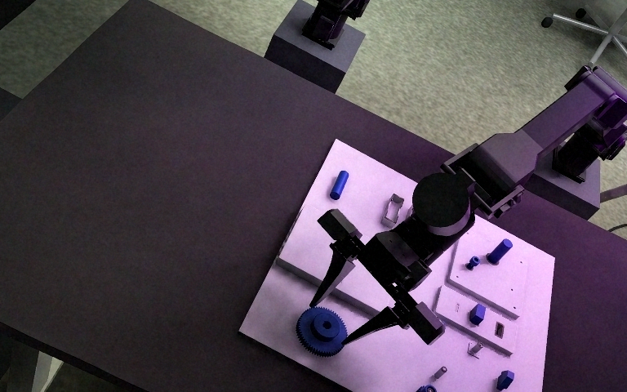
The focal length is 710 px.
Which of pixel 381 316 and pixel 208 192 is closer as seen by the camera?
pixel 381 316

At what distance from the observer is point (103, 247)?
0.813 m

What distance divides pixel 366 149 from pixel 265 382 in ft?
1.454

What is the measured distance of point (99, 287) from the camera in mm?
780

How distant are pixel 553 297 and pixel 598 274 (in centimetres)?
12.3

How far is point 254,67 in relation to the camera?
1123mm

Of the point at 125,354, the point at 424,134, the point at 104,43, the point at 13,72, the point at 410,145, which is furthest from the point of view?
the point at 424,134

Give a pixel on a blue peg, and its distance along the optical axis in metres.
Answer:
(505, 243), 0.991 metres

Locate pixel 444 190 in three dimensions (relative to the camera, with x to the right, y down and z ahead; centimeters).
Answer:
(13.3, -0.5, 71.6)

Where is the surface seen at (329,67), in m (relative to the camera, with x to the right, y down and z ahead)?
(0.027, -0.220, 1.211)

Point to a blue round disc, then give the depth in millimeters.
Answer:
[312, 329], 824 millimeters

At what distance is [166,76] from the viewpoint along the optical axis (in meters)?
1.035

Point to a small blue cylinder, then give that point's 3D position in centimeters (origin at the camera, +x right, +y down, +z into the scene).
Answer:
(340, 184), at (3.8, -1.7, 99.5)

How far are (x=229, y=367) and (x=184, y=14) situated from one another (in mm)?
2009

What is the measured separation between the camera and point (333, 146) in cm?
106.3

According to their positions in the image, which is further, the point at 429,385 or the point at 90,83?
the point at 90,83

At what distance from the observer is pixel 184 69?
1059 millimetres

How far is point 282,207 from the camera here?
955 mm

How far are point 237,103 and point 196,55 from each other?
0.108 meters

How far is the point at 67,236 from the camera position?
2.642 feet
